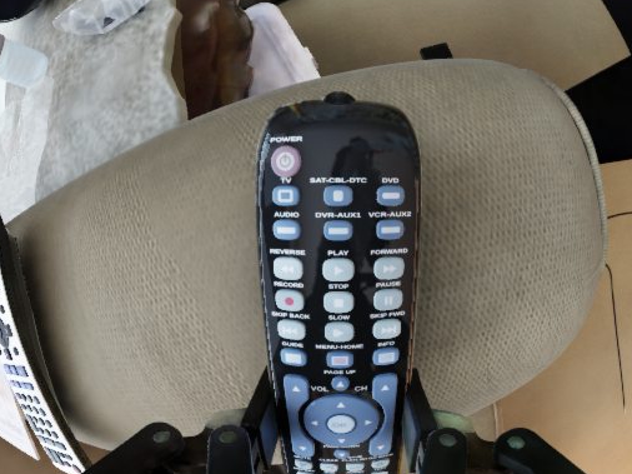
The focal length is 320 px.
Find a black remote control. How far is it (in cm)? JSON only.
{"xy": [312, 166], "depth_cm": 8.4}
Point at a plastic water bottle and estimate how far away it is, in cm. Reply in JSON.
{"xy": [25, 66], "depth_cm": 23.1}
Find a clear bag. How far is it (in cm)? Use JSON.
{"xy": [94, 4], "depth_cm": 23.7}
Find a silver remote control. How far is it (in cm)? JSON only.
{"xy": [8, 277], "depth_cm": 11.1}
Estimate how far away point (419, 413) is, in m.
0.08
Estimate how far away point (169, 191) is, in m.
0.14
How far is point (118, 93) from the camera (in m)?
0.27
